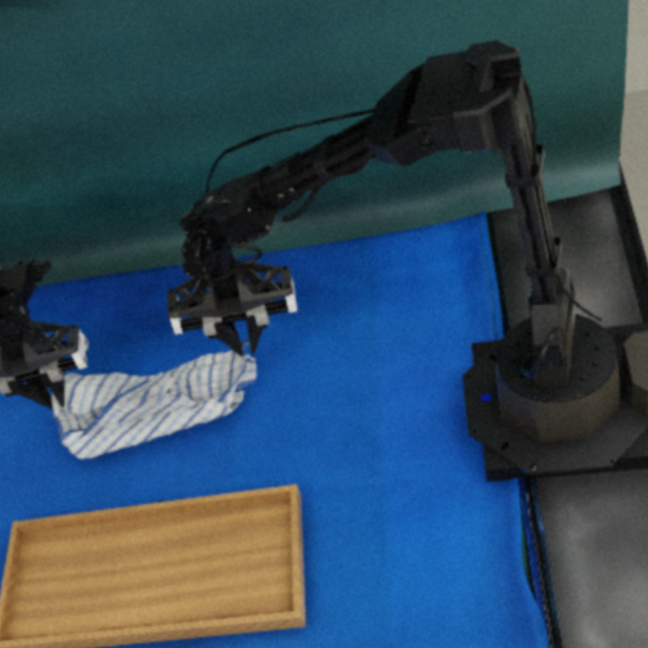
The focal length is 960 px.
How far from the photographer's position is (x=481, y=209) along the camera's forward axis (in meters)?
1.385

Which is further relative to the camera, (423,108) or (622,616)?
(622,616)

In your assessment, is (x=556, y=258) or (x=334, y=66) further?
(x=334, y=66)

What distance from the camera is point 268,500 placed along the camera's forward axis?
1.146 m

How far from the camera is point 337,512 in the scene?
1129 mm

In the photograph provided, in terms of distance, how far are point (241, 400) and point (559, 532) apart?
42.7 centimetres

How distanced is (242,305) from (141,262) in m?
0.426

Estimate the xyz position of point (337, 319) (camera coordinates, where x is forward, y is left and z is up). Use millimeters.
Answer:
(1330, -16, 3)

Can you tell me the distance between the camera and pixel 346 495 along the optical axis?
114.3cm

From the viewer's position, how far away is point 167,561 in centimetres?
111.8

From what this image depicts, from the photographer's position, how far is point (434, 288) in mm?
1332

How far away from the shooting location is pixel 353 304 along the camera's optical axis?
1.343 metres

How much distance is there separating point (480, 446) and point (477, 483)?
50 mm

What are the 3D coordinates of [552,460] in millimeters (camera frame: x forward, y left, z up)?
(1075, -247, -153)

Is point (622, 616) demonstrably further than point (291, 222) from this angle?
No

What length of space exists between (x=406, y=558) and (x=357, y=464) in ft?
0.461

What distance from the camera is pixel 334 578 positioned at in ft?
3.523
